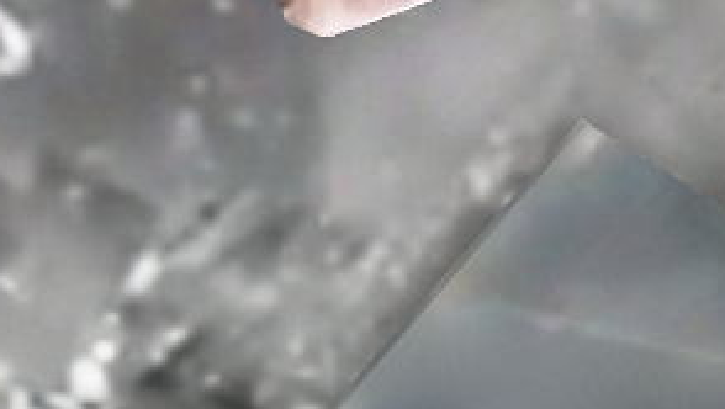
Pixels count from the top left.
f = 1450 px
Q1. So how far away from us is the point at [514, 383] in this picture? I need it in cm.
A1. Close to 18.1 cm.

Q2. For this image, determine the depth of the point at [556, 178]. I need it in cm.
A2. Depth: 17.3 cm.

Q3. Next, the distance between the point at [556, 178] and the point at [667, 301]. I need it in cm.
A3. About 2.2 cm.

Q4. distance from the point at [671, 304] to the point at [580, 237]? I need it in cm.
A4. My estimate is 1.5 cm.

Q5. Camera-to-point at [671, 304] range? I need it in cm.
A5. That's 18.1 cm.

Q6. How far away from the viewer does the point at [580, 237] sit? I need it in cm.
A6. Estimated at 17.6 cm.

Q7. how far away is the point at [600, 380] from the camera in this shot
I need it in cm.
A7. Looks like 18.3 cm.

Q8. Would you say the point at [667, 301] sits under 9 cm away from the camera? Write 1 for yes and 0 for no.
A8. 0

